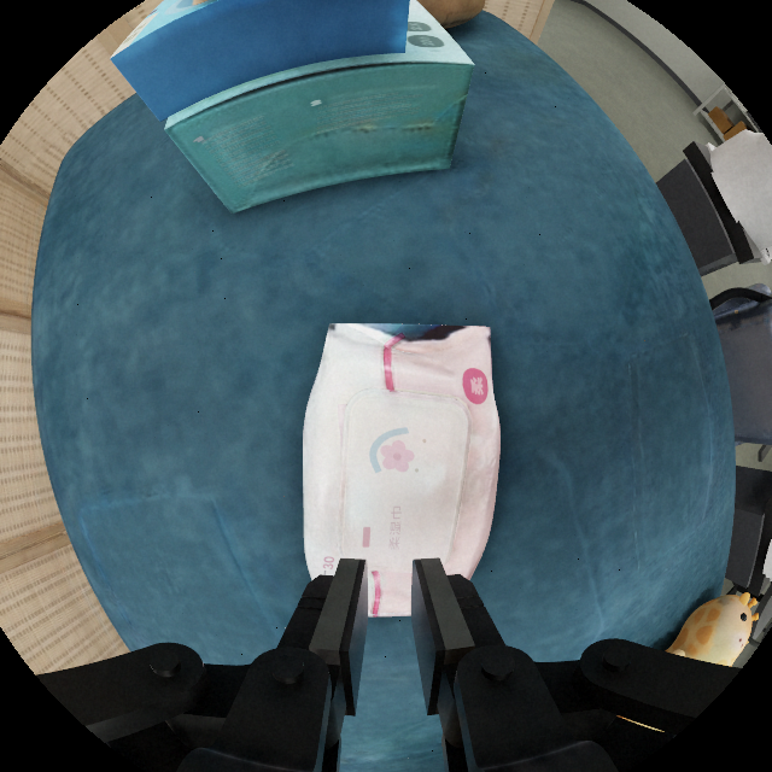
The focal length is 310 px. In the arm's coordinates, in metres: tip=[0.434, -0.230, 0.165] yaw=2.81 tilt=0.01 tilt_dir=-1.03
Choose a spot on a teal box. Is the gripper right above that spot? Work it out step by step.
Teal box: pixel (244, 126)
Spot straight below the gripper: (388, 506)
Error right in the image ≈ -0.076 m
Error up in the image ≈ 0.194 m
Image right, in the arm's axes = (cos(yaw), sin(yaw)) = (cos(2.81), sin(2.81)) = (-0.946, 0.326)
Image up, in the arm's axes = (-sin(yaw), cos(yaw)) = (-0.326, -0.946)
Move = error right × image right + error up × image up = -0.076 × (-0.946, 0.326) + 0.194 × (-0.326, -0.946) = (0.009, -0.208) m
New position = tip + move = (0.434, -0.230) + (0.009, -0.208) = (0.443, -0.438) m
Length of the move = √(0.009² + (-0.208)²) = 0.208 m
Lined up (within 0.02 m)? 0.208 ≥ 0.02, so no
